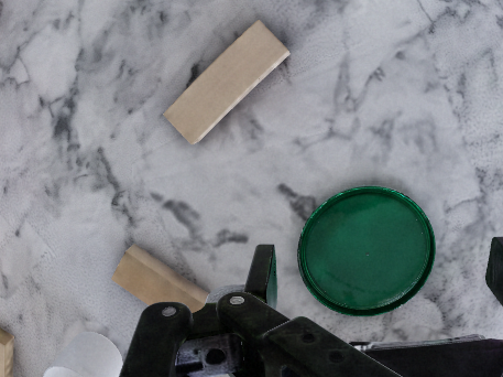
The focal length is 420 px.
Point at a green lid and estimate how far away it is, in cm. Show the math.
Position in the image: (352, 252)
Edge pixels: (297, 251), (435, 251)
Size in the image = 435 - 297 = 138 px
True size ~ 8.9 cm
Distance from the camera = focal length * true size / size in the image = 420 * 8.9 / 138 = 27.1 cm
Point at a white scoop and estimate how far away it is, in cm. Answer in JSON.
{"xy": [73, 376], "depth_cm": 27.0}
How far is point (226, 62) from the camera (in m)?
0.214
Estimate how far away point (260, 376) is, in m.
0.114
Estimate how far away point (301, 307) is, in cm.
27.2
